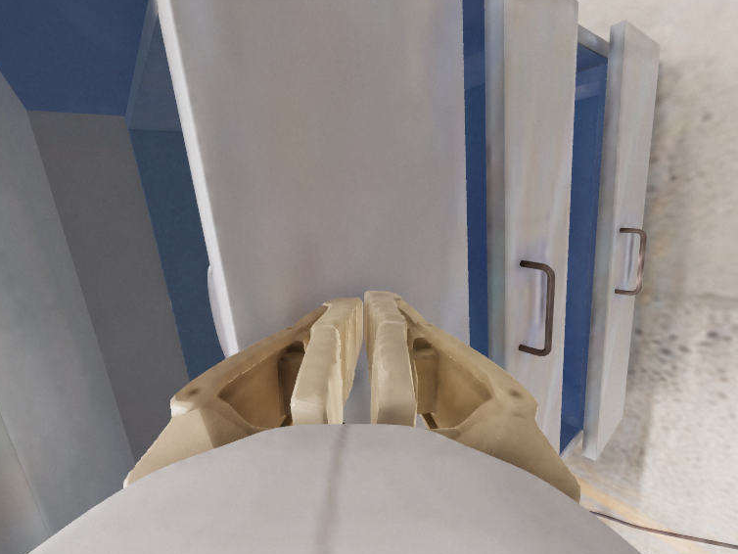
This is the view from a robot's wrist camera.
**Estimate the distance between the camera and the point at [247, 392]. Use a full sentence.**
Judging by eye, the point at [247, 392] is 89 millimetres from the camera.

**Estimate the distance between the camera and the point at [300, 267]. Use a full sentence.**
Judging by eye, the point at [300, 267] is 139 millimetres from the camera.

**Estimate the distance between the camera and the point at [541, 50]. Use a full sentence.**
Judging by eye, the point at [541, 50] is 301 millimetres from the camera.

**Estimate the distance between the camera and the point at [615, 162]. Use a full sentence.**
Judging by eye, the point at [615, 162] is 420 millimetres from the camera.

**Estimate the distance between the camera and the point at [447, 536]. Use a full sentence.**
Judging by eye, the point at [447, 536] is 28 millimetres from the camera.

